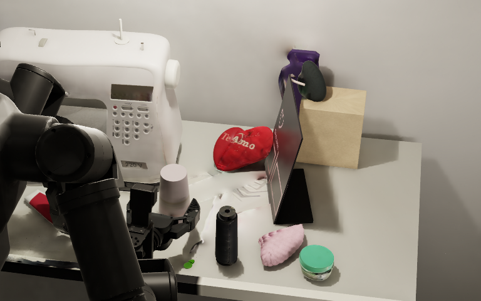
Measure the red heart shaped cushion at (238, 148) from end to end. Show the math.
Real span ≈ 13.2 cm
Edges: (213, 150), (271, 147)
Span in pixels = √((271 - 213)² + (150 - 147)²) = 58 px
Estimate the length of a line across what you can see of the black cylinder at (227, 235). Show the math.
Real span ≈ 4.4 cm
Edges: (215, 235), (237, 235)
Span in pixels = 237 - 215 = 22 px
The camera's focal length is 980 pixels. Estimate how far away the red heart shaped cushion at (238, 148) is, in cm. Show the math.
Distance from the camera = focal length × real span / span in pixels = 980 × 13.2 / 58 = 223.0 cm
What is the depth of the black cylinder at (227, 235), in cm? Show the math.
Distance from the camera = focal length × real span / span in pixels = 980 × 4.4 / 22 = 196.0 cm
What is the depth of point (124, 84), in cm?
198.7
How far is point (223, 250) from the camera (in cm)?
193.2
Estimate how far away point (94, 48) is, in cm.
199.8
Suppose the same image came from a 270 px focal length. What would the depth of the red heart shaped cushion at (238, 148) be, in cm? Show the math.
Distance from the camera = focal length × real span / span in pixels = 270 × 13.2 / 58 = 61.4 cm
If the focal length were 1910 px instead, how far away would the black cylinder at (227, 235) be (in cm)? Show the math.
Distance from the camera = focal length × real span / span in pixels = 1910 × 4.4 / 22 = 382.0 cm
